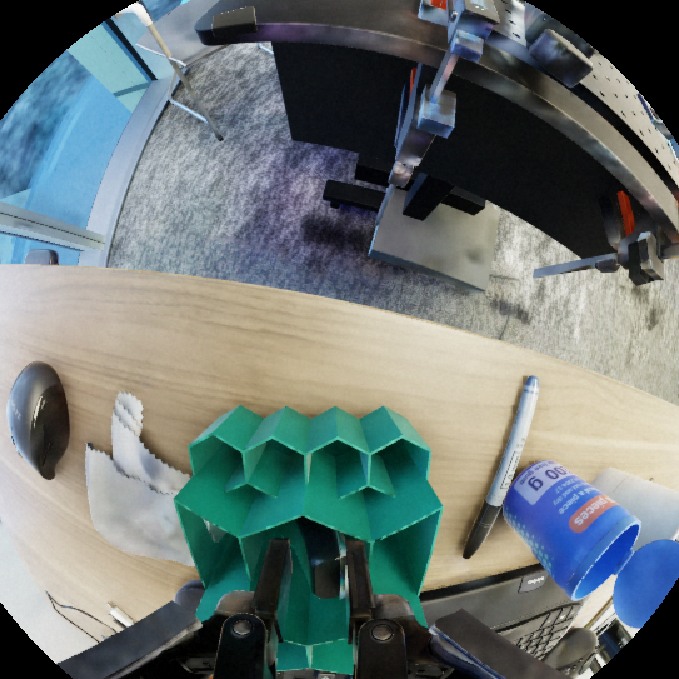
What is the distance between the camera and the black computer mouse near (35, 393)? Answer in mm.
Around 111 mm.
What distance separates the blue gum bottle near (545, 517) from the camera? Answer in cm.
It's 10.5 cm away.
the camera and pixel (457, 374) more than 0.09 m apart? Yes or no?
Yes.
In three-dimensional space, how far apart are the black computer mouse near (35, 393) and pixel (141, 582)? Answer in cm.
I get 20.1 cm.
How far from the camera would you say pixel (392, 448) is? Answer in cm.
The camera is 14.5 cm from pixel (392, 448).
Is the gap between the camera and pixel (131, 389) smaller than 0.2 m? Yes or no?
Yes.
